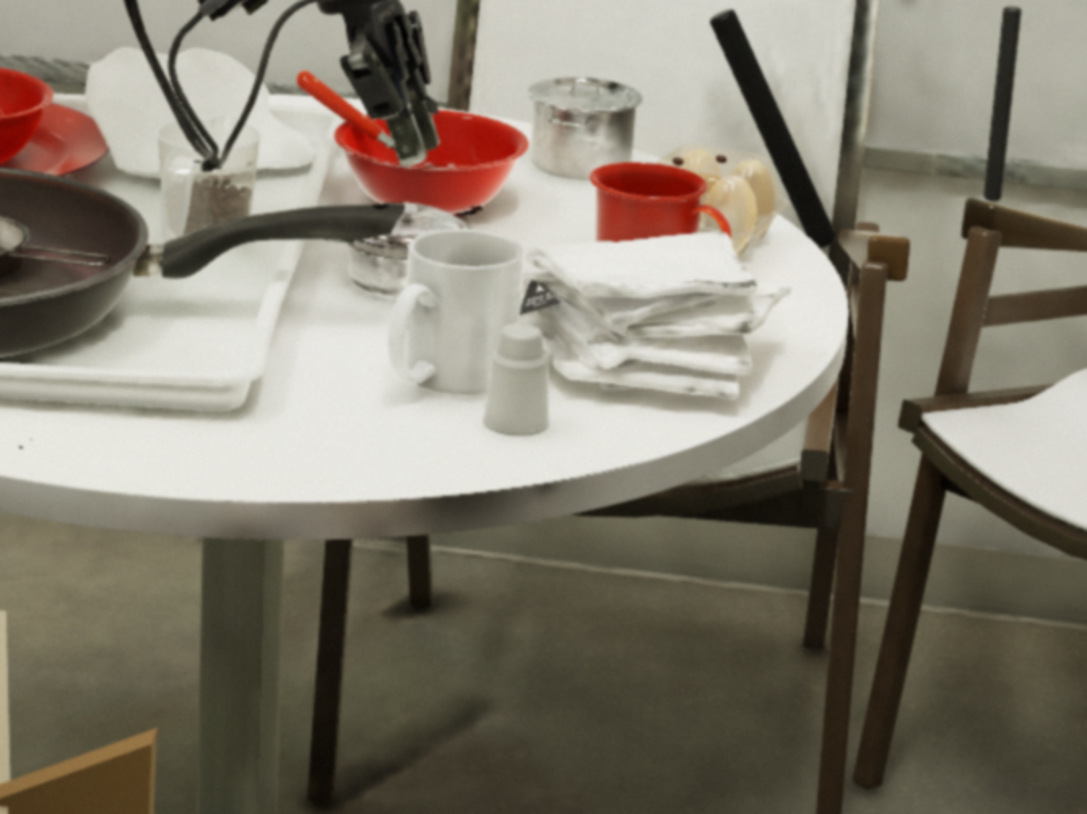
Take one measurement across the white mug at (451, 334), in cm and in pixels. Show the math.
True span ≈ 12.5 cm
Edge pixels: (437, 393), (476, 230)
Span in pixels = sqrt((476 - 437)^2 + (393 - 230)^2) = 168 px
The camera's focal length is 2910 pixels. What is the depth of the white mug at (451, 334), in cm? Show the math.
Depth = focal length * true span / span in pixels = 2910 * 12.5 / 168 = 216.5 cm
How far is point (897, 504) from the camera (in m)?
3.373
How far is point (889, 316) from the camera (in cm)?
329.5
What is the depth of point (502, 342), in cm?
199.6
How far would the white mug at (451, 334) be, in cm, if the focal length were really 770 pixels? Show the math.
Depth = focal length * true span / span in pixels = 770 * 12.5 / 168 = 57.3 cm
